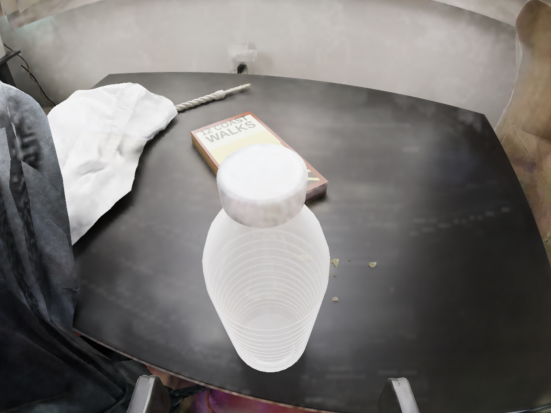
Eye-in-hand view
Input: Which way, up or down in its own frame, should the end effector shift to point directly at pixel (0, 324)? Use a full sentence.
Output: In gripper coordinates, pointing straight at pixel (0, 324) requires the gripper to move down.
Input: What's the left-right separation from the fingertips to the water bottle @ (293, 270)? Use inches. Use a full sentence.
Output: With respect to the gripper tips, the lateral displacement of the water bottle @ (293, 270) is 0.3 in to the right.
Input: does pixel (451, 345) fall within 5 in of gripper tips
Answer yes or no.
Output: No
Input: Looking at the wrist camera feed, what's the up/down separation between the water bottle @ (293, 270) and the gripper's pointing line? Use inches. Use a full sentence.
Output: For the arm to point straight at the water bottle @ (293, 270), its up/down shift in the gripper's own frame is 1.6 in up.
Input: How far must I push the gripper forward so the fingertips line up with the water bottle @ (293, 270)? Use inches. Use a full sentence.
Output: The gripper's remaining advance to be level with the water bottle @ (293, 270) is 0.6 in.
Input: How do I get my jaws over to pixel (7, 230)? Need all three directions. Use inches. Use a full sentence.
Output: To land the fingertips on pixel (7, 230), translate the gripper 9.0 in to the left, 0.3 in up and 3.4 in forward.
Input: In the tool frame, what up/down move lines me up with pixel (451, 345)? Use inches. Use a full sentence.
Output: The up/down offset of pixel (451, 345) from the tool axis, in the gripper's frame, is 4.5 in down.
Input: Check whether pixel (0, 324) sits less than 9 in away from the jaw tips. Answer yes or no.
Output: No
